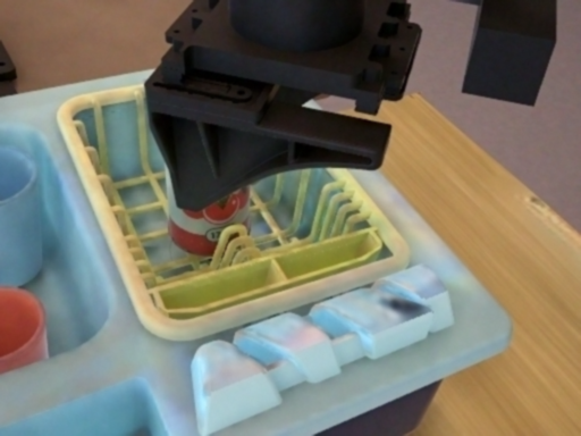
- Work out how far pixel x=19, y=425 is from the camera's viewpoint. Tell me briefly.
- 259 mm.
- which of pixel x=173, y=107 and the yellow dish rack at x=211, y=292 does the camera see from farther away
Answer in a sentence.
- The yellow dish rack at x=211, y=292 is deeper.
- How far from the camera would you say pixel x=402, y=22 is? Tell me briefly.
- Roughly 304 mm from the viewpoint.
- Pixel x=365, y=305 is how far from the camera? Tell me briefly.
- 291 mm or so.
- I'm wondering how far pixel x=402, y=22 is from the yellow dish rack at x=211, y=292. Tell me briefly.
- approx 150 mm
